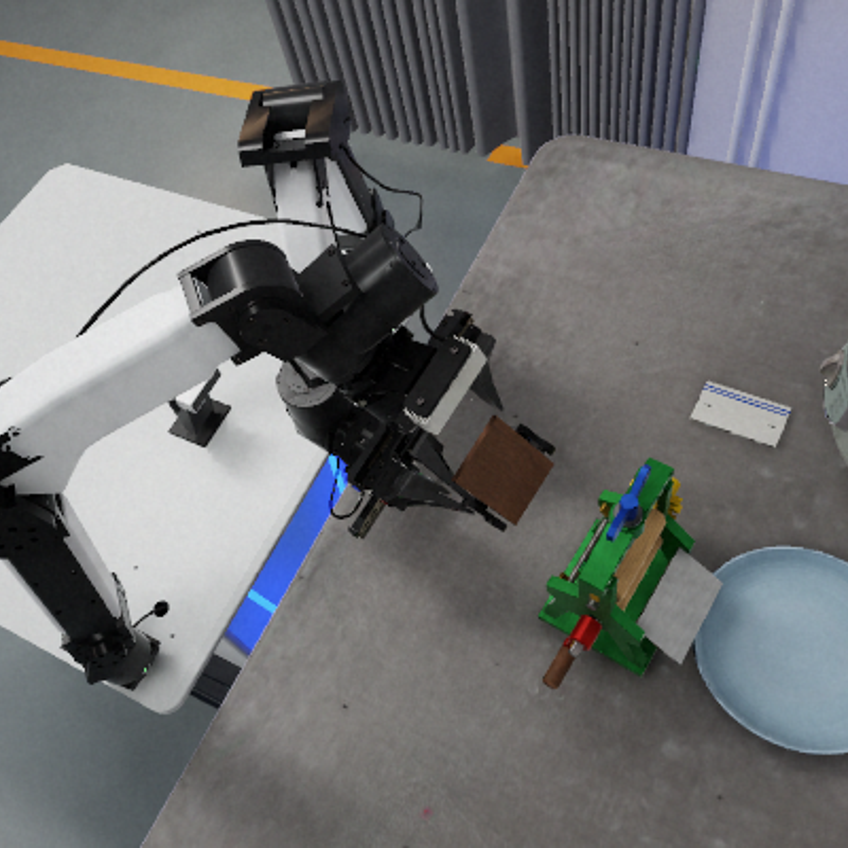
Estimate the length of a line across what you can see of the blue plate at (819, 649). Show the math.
Actual span ≈ 19.2 cm
Opposite edges: (778, 744), (839, 559)
Span in pixels = √((839 - 778)² + (744 - 559)²) = 195 px
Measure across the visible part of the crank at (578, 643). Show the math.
Actual span ≈ 8.2 cm
Opposite edges: (549, 688), (594, 619)
Span in pixels = √((594 - 549)² + (688 - 619)²) = 82 px
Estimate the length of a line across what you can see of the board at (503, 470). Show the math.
Actual span ≈ 8.8 cm
Opposite edges: (477, 512), (529, 430)
Span in pixels = √((529 - 477)² + (512 - 430)²) = 97 px
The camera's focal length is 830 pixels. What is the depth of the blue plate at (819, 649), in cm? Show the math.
Distance from the camera = focal length · actual span / span in pixels = 830 · 19.2 / 195 = 81.7 cm
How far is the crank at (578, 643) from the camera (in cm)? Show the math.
Distance from the camera = focal length · actual span / span in pixels = 830 · 8.2 / 82 = 83.0 cm
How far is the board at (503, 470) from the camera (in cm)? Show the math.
Distance from the camera = focal length · actual span / span in pixels = 830 · 8.8 / 97 = 75.3 cm
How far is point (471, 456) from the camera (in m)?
0.71
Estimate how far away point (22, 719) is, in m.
1.73
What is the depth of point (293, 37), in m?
2.24
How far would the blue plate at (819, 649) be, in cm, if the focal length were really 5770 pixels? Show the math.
Distance from the camera = focal length · actual span / span in pixels = 5770 · 19.2 / 195 = 568.1 cm
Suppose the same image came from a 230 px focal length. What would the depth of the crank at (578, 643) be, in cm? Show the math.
Distance from the camera = focal length · actual span / span in pixels = 230 · 8.2 / 82 = 23.0 cm
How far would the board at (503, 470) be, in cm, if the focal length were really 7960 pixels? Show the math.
Distance from the camera = focal length · actual span / span in pixels = 7960 · 8.8 / 97 = 722.1 cm
